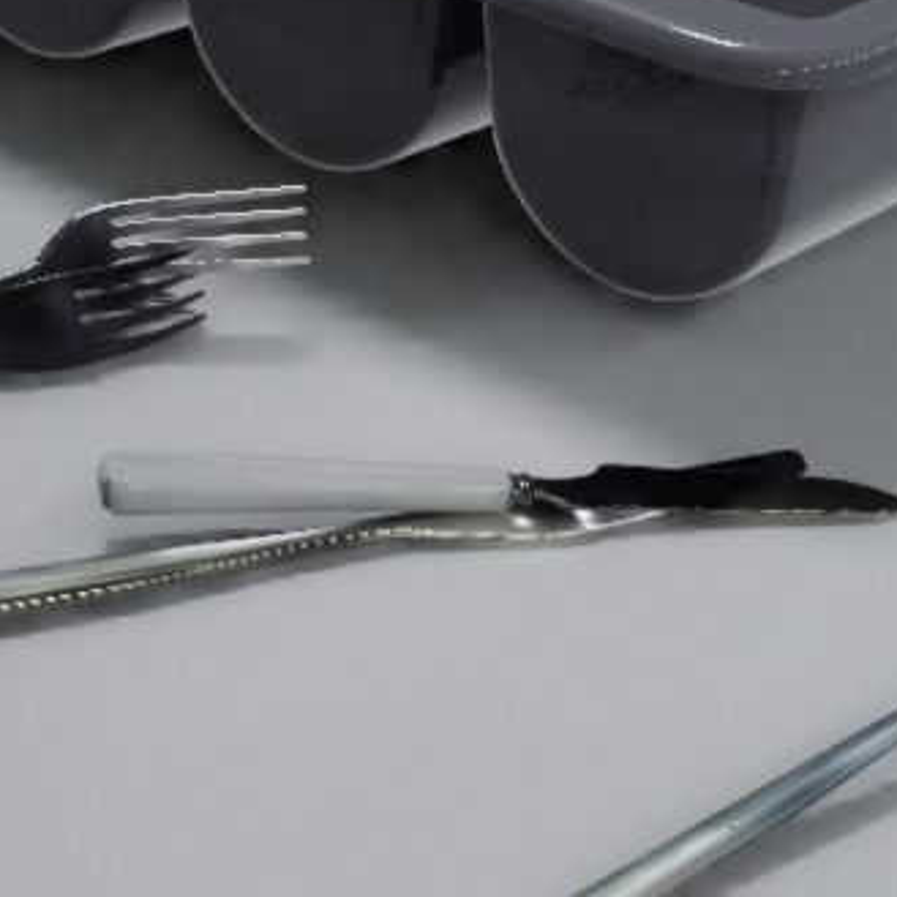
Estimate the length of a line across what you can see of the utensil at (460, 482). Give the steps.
True size ≈ 18.4 cm
Edge pixels: (98, 482), (858, 482)
Size in pixels = 858 − 98 = 760 px
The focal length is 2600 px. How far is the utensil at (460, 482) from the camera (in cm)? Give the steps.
Distance from the camera = focal length × true size / size in pixels = 2600 × 18.4 / 760 = 62.9 cm
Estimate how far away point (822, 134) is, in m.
0.690
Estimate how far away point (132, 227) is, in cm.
67.6
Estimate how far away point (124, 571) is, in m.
0.573
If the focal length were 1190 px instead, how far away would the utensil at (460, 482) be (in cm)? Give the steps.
Distance from the camera = focal length × true size / size in pixels = 1190 × 18.4 / 760 = 28.8 cm
